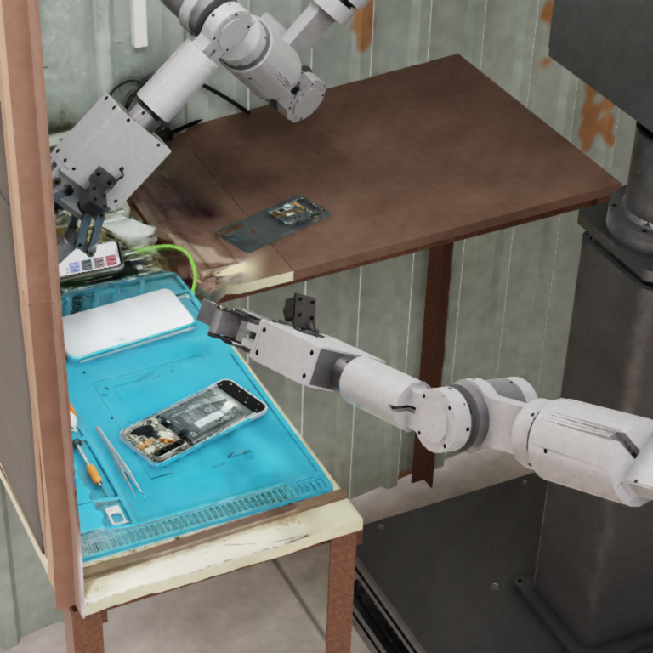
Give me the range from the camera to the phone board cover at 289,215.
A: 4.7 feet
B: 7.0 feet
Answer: B
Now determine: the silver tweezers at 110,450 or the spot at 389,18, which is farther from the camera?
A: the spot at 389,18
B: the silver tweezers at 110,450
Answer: A
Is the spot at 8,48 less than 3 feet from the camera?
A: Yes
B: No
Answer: B
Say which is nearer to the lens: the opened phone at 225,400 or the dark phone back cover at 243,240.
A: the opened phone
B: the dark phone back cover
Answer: A
